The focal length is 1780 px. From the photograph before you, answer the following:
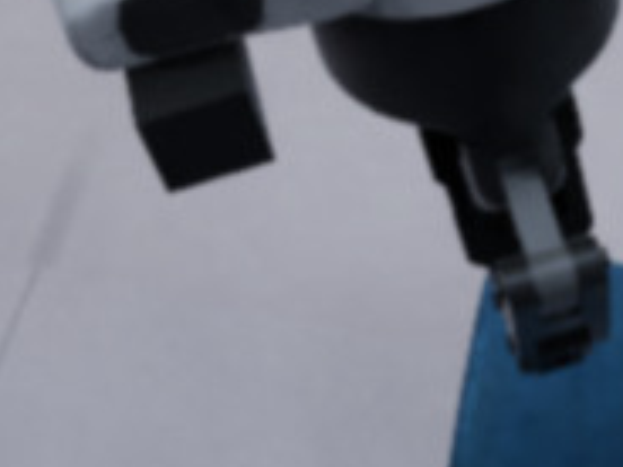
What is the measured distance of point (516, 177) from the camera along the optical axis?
16.75 inches

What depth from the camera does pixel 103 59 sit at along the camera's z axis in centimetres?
37.6

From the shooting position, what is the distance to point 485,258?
0.465 meters

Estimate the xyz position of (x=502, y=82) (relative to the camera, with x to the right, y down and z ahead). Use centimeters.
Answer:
(4.3, -3.4, 40.0)

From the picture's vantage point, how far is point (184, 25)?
14.65 inches

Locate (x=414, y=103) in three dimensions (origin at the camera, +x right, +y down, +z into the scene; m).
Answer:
(0.024, -0.030, 0.407)

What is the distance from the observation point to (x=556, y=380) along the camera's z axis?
2.411ft

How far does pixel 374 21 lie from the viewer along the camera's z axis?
387 millimetres

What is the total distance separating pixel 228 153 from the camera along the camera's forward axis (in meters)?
0.388

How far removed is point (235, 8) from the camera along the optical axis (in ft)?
1.210

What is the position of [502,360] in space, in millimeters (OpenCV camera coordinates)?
(79, 52, 740)

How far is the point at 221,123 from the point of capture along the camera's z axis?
1.244 ft
